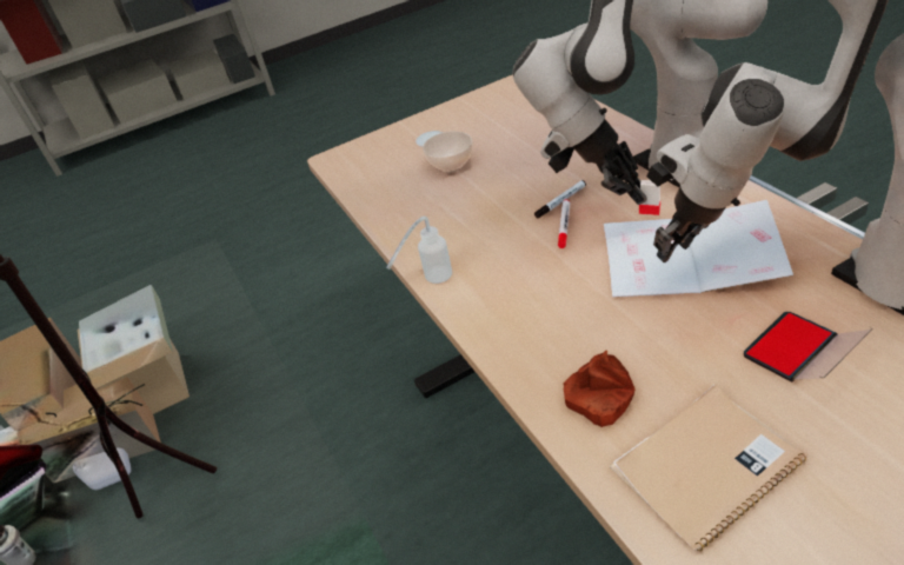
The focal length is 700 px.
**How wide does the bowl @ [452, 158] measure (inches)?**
4 in

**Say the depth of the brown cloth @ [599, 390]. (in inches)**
41 in

